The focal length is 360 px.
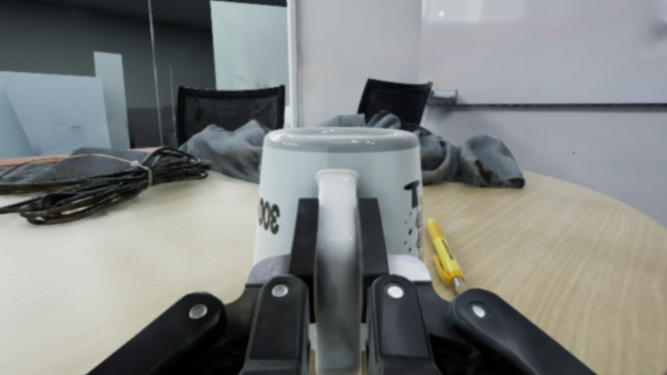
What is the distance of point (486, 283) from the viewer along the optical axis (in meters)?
0.246

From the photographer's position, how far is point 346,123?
1.841ft

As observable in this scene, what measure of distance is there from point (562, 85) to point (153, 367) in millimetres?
1642

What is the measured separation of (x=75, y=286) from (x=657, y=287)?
387 millimetres

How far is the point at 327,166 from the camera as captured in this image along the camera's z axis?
0.475 ft

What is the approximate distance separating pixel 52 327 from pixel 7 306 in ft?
0.158

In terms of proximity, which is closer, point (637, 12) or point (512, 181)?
point (512, 181)

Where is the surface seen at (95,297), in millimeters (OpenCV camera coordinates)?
(-149, 69, 230)

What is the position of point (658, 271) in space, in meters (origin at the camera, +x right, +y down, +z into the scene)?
(0.237, 0.062, 0.263)

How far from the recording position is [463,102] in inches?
63.81

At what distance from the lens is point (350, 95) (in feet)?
6.704

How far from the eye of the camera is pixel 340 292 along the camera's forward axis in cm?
11.4

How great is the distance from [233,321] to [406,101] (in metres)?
1.446

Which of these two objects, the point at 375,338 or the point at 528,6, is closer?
the point at 375,338

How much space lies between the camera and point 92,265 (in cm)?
27.6

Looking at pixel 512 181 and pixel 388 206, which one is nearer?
pixel 388 206

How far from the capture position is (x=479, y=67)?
5.092 feet
